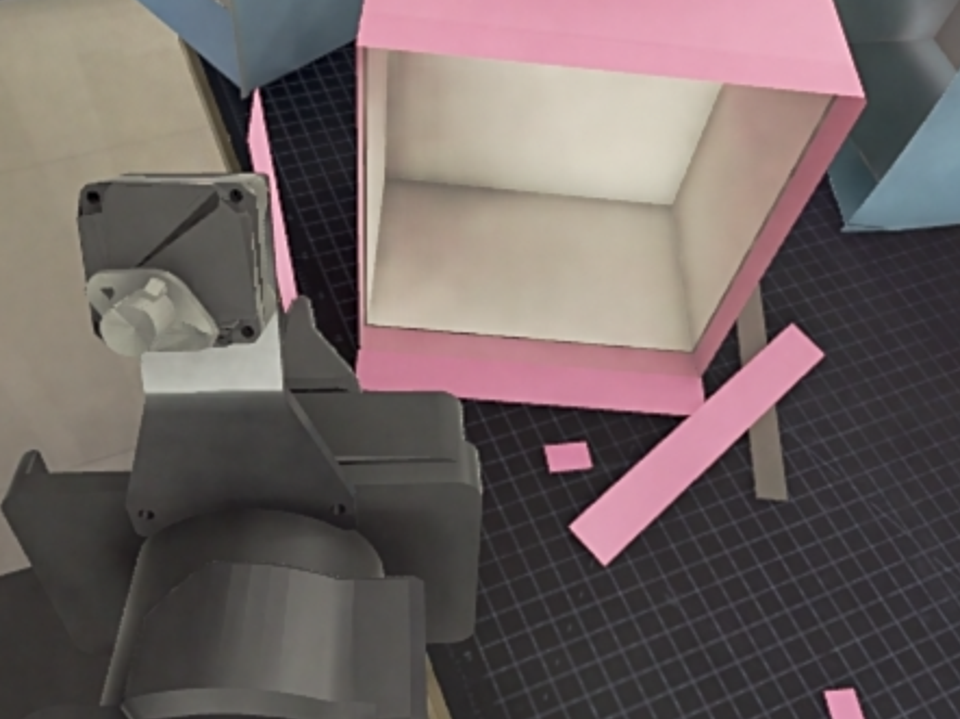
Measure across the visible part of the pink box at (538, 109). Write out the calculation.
True size ~ 16.3 cm
Endpoints: (358, 88), (840, 146)
Size in the image = sqrt((840 - 358)**2 + (146 - 88)**2) = 485 px
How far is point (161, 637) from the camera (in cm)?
15.3
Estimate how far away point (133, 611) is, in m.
0.17
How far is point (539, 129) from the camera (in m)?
0.41
